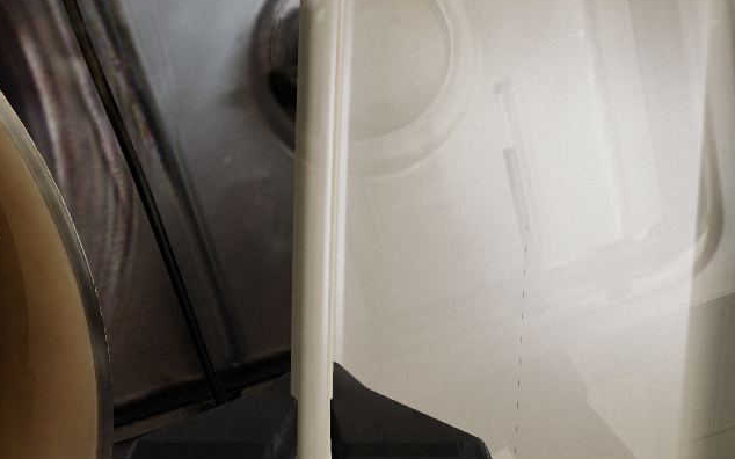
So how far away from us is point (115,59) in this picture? I'd say 29.9 cm.
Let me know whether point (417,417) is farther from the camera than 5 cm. Yes
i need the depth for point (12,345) Roughly 26.5 cm.
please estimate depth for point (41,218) Close to 21.8 cm.
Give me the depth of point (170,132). I'd say 31.1 cm.
